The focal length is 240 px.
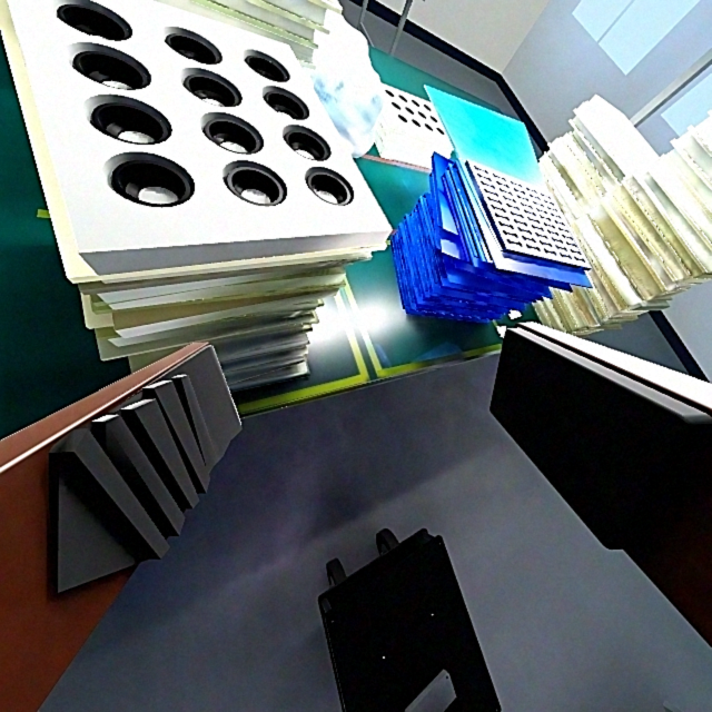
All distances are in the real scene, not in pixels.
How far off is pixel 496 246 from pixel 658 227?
59.6cm

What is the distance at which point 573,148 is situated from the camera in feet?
2.812

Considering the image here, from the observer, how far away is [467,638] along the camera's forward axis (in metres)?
0.802

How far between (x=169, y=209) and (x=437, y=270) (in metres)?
0.511

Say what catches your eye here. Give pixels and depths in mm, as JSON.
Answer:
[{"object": "blue board", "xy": [539, 219], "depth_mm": 542}, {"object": "white tray", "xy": [596, 125], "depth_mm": 762}]

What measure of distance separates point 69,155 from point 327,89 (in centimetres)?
72.8

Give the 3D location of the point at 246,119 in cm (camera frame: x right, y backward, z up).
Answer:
(-10.0, -21.5, 21.6)

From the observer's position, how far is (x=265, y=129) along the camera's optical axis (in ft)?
0.720

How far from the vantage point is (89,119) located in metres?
0.167

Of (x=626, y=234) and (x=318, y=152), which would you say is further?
(x=626, y=234)

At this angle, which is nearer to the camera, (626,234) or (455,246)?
(455,246)

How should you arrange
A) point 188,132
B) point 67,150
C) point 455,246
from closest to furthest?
point 67,150, point 188,132, point 455,246

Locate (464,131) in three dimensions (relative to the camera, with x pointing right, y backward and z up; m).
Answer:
(0.262, -0.569, 0.542)

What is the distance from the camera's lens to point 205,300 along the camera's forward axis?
24.4 cm

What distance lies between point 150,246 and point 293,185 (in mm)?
126

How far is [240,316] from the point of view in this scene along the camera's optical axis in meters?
0.298

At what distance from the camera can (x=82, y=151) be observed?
0.149 meters

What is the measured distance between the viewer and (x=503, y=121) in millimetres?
661
